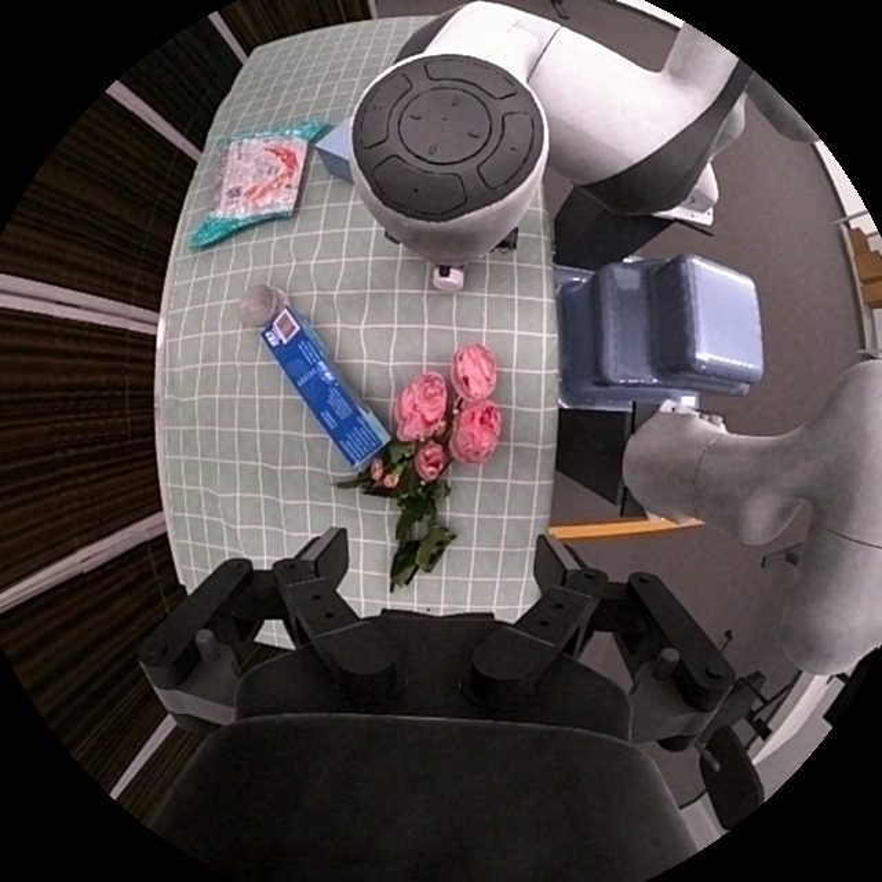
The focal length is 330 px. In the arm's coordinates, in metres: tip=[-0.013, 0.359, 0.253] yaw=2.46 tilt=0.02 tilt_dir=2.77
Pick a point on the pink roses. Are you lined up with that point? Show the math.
Pink roses: pixel (389, 477)
Spot straight below the gripper: (442, 462)
Gap right in the picture ≈ -0.060 m
Gap up in the picture ≈ -0.020 m
Picture right, in the arm's axes = (cos(yaw), sin(yaw)) = (cos(2.46), sin(2.46)) = (-0.777, 0.630)
Picture up, in the arm's axes = (-sin(yaw), cos(yaw)) = (-0.630, -0.777)
Move = gap right × picture right + gap up × picture up = -0.060 × (-0.777, 0.630) + (-0.020) × (-0.630, -0.777) = (0.059, -0.022) m
Target = tip + move = (-0.013, 0.359) + (0.059, -0.022) = (0.046, 0.337) m
Length of the move = √(0.059² + (-0.022)²) = 0.063 m
Lined up (within 0.02 m)? 0.063 ≥ 0.02, so no
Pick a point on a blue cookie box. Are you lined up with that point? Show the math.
Blue cookie box: pixel (283, 341)
Spot straight below the gripper: (442, 462)
Gap right in the picture ≈ -0.194 m
Gap up in the picture ≈ 0.139 m
Picture right, in the arm's axes = (cos(yaw), sin(yaw)) = (cos(2.46), sin(2.46)) = (-0.777, 0.630)
Picture up, in the arm's axes = (-sin(yaw), cos(yaw)) = (-0.630, -0.777)
Move = gap right × picture right + gap up × picture up = -0.194 × (-0.777, 0.630) + 0.139 × (-0.630, -0.777) = (0.063, -0.230) m
Target = tip + move = (-0.013, 0.359) + (0.063, -0.230) = (0.050, 0.129) m
Length of the move = √(0.063² + (-0.230)²) = 0.238 m
Lined up (within 0.02 m)? 0.238 ≥ 0.02, so no
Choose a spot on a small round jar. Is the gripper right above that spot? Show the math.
Small round jar: pixel (255, 305)
Spot straight below the gripper: (442, 462)
Gap right in the picture ≈ -0.254 m
Gap up in the picture ≈ 0.197 m
Picture right, in the arm's axes = (cos(yaw), sin(yaw)) = (cos(2.46), sin(2.46)) = (-0.777, 0.630)
Picture up, in the arm's axes = (-sin(yaw), cos(yaw)) = (-0.630, -0.777)
Move = gap right × picture right + gap up × picture up = -0.254 × (-0.777, 0.630) + 0.197 × (-0.630, -0.777) = (0.073, -0.313) m
Target = tip + move = (-0.013, 0.359) + (0.073, -0.313) = (0.060, 0.046) m
Length of the move = √(0.073² + (-0.313)²) = 0.321 m
Lined up (within 0.02 m)? 0.321 ≥ 0.02, so no
